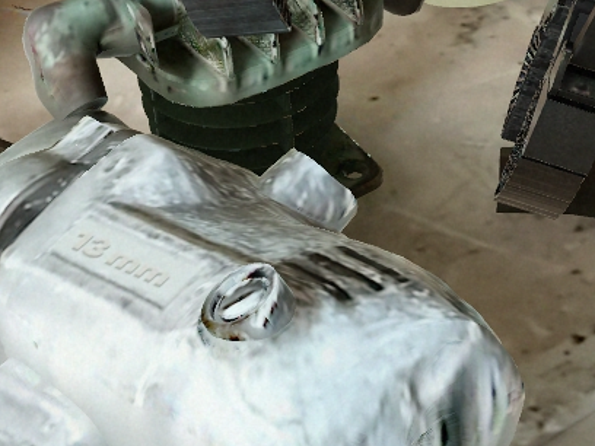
> Say the depth of pixel (56, 217). No need to be exact.
The depth of pixel (56, 217) is 88 cm.
> Which sits closer to the camera, pixel (152, 61) or pixel (161, 416), in this frame?
In the depth comparison of pixel (152, 61) and pixel (161, 416), the closer one is pixel (161, 416).
> How far do you reckon pixel (56, 217) is from pixel (161, 416)? No need to be exact.
In the real scene, pixel (56, 217) and pixel (161, 416) are separated by 12 cm, point to point.
> Depth of pixel (32, 268) from the viewer? No need to be exact.
In this image, the depth of pixel (32, 268) is roughly 86 cm.
